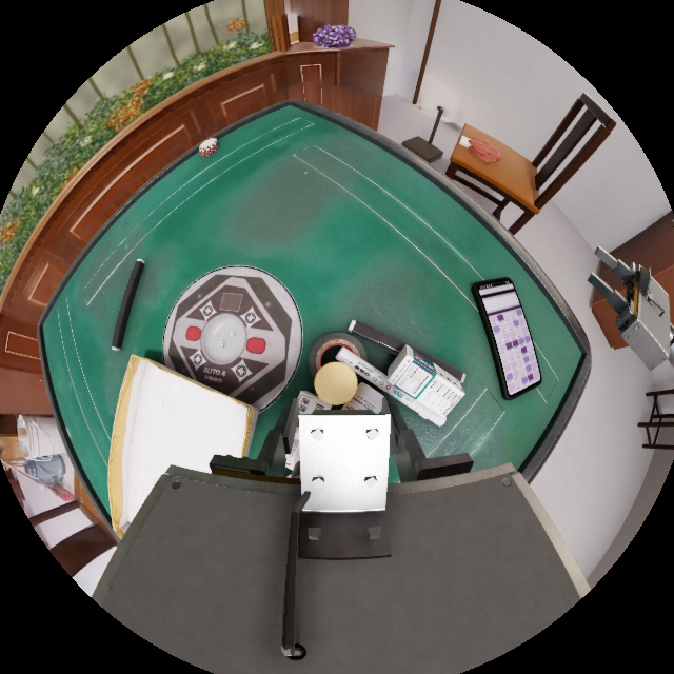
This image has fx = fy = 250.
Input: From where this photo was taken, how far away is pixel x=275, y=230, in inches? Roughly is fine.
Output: 12 inches
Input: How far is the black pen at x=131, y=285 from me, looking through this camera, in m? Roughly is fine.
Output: 0.28 metres
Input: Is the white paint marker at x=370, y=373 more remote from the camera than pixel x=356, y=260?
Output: No
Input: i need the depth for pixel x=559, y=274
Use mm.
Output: 1155 millimetres
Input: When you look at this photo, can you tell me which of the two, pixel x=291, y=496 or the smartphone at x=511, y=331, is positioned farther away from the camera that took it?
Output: The smartphone at x=511, y=331
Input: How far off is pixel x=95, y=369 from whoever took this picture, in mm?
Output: 269 millimetres
